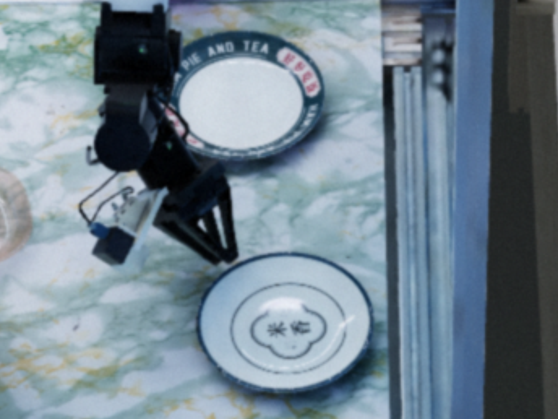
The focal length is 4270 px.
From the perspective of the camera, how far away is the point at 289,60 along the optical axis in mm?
4571

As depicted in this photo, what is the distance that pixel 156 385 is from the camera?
14.136 feet

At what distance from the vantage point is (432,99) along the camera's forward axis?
4615mm

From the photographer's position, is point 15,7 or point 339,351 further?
point 15,7

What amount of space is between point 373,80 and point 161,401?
481 millimetres

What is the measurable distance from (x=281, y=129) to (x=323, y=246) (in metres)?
0.161

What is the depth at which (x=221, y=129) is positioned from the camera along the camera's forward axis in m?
4.519

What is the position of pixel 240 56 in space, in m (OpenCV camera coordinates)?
(-0.041, -0.164, 4.582)

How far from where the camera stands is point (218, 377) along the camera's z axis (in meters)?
4.314

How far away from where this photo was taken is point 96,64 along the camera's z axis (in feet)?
14.066

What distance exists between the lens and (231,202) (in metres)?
4.336

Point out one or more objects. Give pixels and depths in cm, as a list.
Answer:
- white plate (248,319): 435.3 cm

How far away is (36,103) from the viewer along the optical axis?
4.556 m

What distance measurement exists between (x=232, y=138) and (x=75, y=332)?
298mm

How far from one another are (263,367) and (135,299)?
0.163 m

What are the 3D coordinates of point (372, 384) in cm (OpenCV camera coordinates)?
(9.4, 17.6, 430.4)
